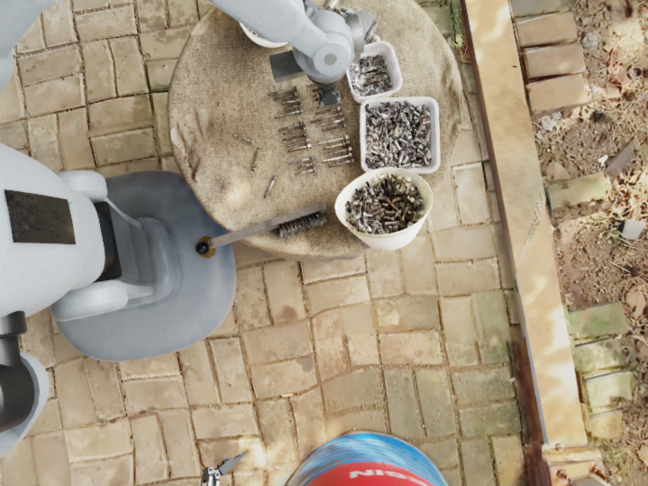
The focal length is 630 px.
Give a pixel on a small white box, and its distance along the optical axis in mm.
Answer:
(389, 56), 1195 mm

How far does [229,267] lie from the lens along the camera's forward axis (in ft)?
6.167

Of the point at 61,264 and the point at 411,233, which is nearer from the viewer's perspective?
the point at 61,264

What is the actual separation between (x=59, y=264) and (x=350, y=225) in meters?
0.526

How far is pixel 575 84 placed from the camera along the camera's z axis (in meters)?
2.126

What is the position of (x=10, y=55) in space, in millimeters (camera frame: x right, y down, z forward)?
(-426, -254, 829)

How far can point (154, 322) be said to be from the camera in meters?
1.816

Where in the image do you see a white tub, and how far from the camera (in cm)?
[397, 237], 112.7 cm

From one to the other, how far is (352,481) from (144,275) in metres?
0.743

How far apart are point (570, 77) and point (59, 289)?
1.840 metres

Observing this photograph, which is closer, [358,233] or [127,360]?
[358,233]

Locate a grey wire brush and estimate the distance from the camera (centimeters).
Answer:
(299, 216), 119.1 centimeters

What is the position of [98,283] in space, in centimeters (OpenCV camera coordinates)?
(-41.8, 7.5, 114.9)

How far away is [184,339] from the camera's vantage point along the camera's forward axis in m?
1.832

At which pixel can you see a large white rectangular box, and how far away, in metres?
[434, 110], 1.191 metres

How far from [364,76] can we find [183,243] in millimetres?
850

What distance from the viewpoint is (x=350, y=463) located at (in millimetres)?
1753

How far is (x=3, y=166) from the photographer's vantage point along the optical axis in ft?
2.637

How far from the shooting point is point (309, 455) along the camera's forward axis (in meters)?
2.066

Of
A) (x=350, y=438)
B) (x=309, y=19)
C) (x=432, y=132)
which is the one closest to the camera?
(x=309, y=19)

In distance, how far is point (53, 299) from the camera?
90.7 cm
